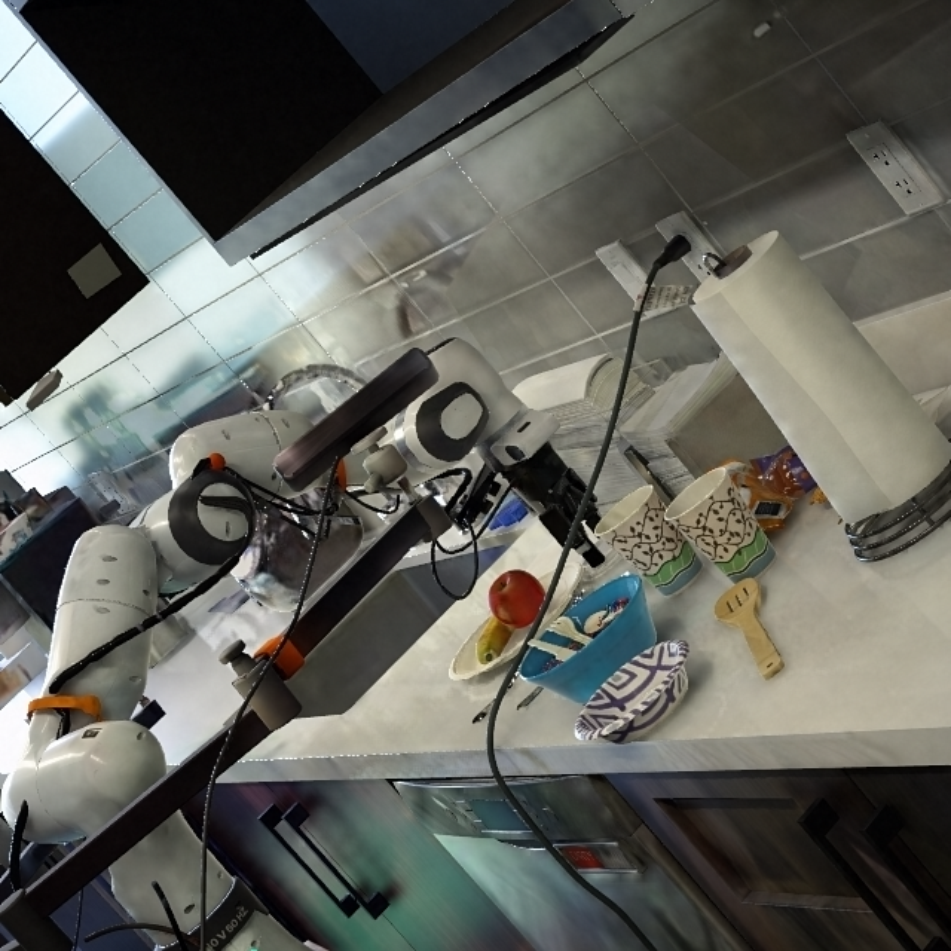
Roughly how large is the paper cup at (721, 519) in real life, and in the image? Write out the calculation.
Real size ≈ 13.6 cm
Edges: (687, 485), (770, 568)
Apparent size = √((770 − 687)² + (568 − 485)²) = 117 px
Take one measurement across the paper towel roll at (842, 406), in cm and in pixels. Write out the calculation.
Real size ≈ 30.6 cm
Edges: (730, 252), (909, 499)
Apparent size = √((909 − 730)² + (499 − 252)²) = 305 px
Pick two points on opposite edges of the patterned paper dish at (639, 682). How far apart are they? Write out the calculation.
Real size ≈ 13.8 cm
Edges: (597, 738), (689, 646)
Apparent size = √((689 − 597)² + (738 − 646)²) = 130 px
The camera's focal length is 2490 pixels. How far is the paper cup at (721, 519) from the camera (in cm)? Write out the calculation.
Depth = focal length × real size ÷ apparent size = 2490 × 13.6 ÷ 117 = 289.4 cm
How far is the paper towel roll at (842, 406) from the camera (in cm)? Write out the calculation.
Depth = focal length × real size ÷ apparent size = 2490 × 30.6 ÷ 305 = 249.8 cm
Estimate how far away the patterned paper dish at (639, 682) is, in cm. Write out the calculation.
Depth = focal length × real size ÷ apparent size = 2490 × 13.8 ÷ 130 = 264.3 cm
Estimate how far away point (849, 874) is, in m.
2.376
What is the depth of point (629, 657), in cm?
276.2
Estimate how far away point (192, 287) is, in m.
4.286
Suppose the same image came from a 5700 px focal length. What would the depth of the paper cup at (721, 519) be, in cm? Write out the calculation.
Depth = focal length × real size ÷ apparent size = 5700 × 13.6 ÷ 117 = 662.6 cm
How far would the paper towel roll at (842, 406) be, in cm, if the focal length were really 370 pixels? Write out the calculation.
Depth = focal length × real size ÷ apparent size = 370 × 30.6 ÷ 305 = 37.1 cm
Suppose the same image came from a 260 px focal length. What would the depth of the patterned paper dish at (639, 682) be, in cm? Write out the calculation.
Depth = focal length × real size ÷ apparent size = 260 × 13.8 ÷ 130 = 27.6 cm
